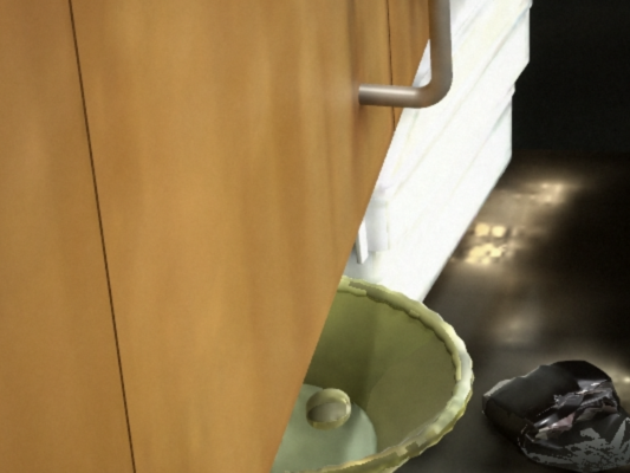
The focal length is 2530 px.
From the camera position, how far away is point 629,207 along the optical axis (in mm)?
1325

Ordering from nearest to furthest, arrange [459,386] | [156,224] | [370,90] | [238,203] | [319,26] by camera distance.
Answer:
[156,224] → [238,203] → [319,26] → [370,90] → [459,386]

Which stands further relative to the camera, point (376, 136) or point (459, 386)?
point (459, 386)

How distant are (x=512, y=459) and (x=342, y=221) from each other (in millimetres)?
251

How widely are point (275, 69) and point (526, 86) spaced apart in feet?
2.06

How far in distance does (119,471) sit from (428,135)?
0.52 m

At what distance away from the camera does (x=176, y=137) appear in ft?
2.38

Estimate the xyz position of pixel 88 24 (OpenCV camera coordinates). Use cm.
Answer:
(-5.7, -5.3, 63.6)

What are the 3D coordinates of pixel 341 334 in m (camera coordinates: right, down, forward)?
(0.012, 0.046, 1.188)

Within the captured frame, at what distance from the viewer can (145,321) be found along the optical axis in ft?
2.32

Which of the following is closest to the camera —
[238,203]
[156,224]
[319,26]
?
[156,224]

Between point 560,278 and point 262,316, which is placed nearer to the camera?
point 262,316

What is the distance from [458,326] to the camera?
125.1 cm

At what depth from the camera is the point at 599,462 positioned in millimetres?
1157

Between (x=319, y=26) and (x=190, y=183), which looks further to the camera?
(x=319, y=26)

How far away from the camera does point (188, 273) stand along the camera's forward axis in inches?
29.43

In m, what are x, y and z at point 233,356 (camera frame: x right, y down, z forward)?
(-0.026, 0.038, 0.808)

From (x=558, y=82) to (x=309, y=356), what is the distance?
55.6 centimetres

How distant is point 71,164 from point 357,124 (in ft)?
1.14

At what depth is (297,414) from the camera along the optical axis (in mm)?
1197

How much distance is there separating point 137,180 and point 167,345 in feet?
0.21

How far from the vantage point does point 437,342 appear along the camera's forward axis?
114.3 centimetres

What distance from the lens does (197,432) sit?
772mm
